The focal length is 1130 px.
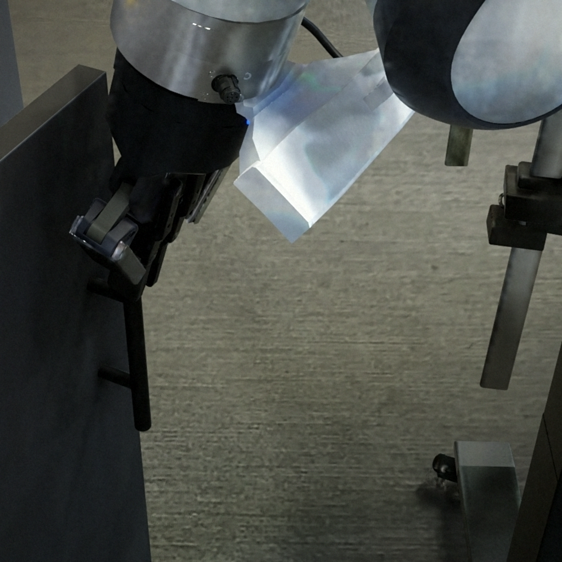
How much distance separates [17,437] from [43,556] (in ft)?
0.39

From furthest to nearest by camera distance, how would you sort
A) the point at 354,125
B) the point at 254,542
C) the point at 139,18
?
the point at 254,542 → the point at 354,125 → the point at 139,18

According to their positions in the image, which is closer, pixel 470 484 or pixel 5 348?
pixel 5 348

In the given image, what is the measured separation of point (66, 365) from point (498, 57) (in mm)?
378

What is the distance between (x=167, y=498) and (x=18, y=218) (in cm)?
89.2

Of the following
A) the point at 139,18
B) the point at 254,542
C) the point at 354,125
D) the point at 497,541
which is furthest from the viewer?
the point at 254,542

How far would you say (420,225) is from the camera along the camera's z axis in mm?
1888

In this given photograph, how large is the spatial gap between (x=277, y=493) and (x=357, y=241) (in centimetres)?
54.0

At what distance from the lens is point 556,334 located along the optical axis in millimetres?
1695

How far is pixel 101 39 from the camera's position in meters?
2.33

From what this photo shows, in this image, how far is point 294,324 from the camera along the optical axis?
5.552ft

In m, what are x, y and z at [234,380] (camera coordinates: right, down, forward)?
(-0.066, 0.142, 1.600)

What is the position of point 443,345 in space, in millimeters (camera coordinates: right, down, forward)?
(241, 96, 1668)

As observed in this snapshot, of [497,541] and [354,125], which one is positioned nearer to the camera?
[354,125]

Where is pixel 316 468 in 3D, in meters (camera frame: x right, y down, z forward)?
(0.047, 0.247, 1.483)

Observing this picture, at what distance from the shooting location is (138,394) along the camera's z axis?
28.99 inches

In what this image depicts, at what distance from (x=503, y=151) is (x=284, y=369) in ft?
2.30

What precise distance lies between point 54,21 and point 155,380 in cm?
108.8

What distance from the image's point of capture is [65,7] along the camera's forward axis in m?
2.43

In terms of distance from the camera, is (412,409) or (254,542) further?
(412,409)

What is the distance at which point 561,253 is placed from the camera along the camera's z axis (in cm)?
184.3

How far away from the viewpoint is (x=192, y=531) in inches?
55.11

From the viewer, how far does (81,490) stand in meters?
0.78
